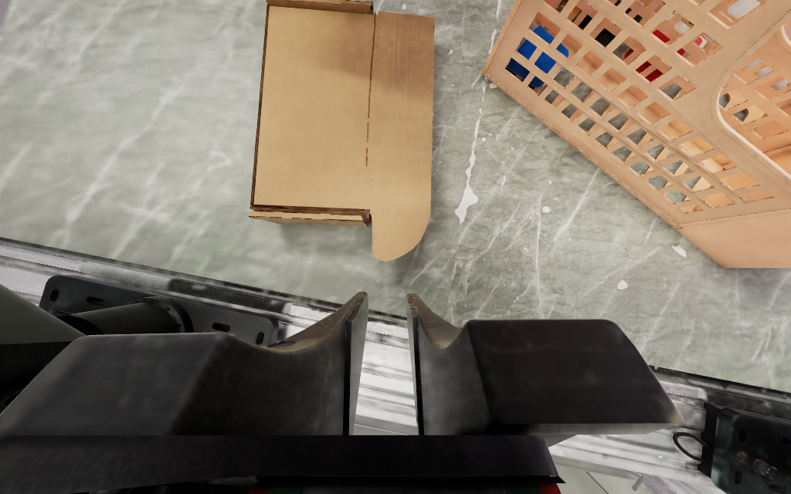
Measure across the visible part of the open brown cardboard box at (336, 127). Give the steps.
Actual size: about 14.4 cm
Endpoints: (257, 121), (432, 135)
Size in the image = sqrt((432 - 257)^2 + (135 - 121)^2) = 176 px
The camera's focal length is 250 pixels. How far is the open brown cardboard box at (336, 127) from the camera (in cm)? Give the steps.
Distance = focal length * actual size / size in the image = 250 * 14.4 / 176 = 20.5 cm
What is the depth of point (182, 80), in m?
0.256
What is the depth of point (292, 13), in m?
0.209
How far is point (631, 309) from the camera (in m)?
0.248
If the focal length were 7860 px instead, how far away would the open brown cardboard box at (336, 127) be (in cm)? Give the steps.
Distance = focal length * actual size / size in the image = 7860 * 14.4 / 176 = 643.1 cm
